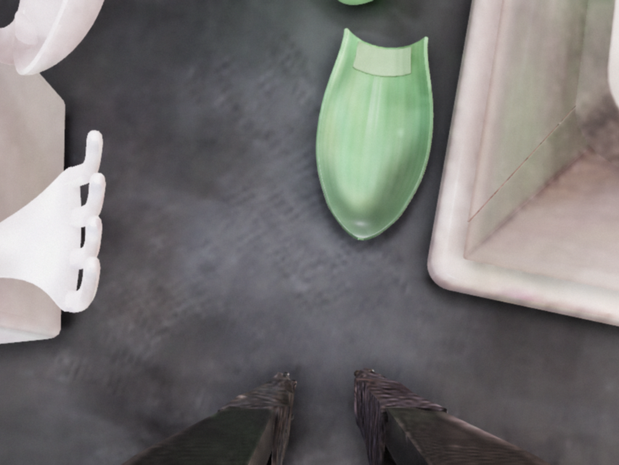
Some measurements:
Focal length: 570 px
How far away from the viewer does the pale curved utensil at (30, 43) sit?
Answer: 0.104 m
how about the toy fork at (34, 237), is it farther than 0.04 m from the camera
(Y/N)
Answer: Y
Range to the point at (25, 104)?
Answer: 0.147 m
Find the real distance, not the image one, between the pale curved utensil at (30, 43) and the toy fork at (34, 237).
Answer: 0.036 m
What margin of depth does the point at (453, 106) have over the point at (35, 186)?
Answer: 0.025 m
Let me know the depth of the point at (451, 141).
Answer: 0.165 m
